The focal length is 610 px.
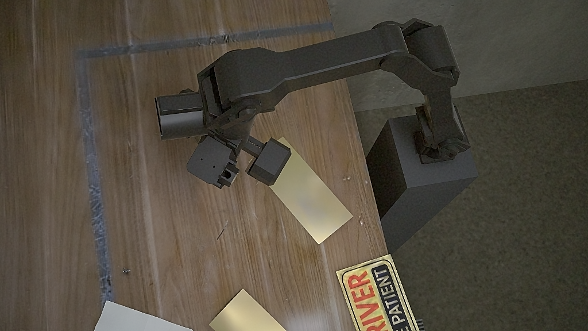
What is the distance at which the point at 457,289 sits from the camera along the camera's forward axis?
194.5 centimetres

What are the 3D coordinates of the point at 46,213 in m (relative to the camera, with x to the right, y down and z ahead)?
(-0.414, 0.080, 1.028)

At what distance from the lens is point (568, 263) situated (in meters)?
2.014

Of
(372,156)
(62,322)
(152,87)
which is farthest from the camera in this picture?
(372,156)

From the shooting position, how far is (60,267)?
99.9 centimetres

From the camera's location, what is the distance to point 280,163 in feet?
2.915

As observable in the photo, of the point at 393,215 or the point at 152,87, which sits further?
the point at 393,215

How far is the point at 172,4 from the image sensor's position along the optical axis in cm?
120.0

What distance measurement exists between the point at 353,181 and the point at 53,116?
21.55 inches

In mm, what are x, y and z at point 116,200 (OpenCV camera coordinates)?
(-302, 60, 1048)

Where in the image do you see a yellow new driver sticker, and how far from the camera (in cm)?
(374,284), 103.8 cm

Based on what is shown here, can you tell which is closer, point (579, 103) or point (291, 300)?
point (291, 300)

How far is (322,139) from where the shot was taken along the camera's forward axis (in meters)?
1.129

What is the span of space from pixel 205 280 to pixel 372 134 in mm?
1208

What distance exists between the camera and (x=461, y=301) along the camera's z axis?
1933 millimetres

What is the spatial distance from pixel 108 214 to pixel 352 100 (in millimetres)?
1173

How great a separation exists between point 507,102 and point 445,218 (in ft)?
1.694

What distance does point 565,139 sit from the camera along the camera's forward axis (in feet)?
7.157
